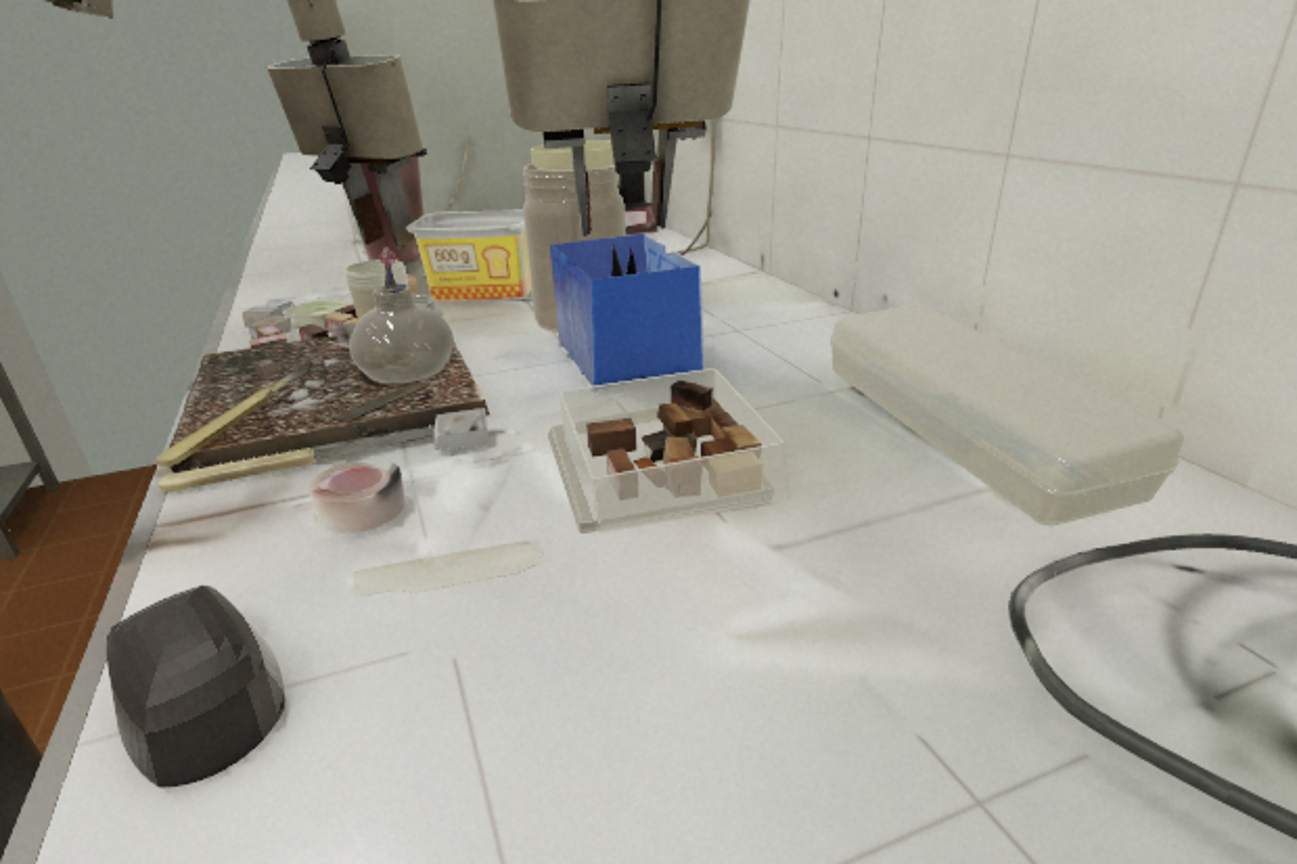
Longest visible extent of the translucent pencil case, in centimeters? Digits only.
24.2
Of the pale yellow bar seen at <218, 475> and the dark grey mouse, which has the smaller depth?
dark grey mouse
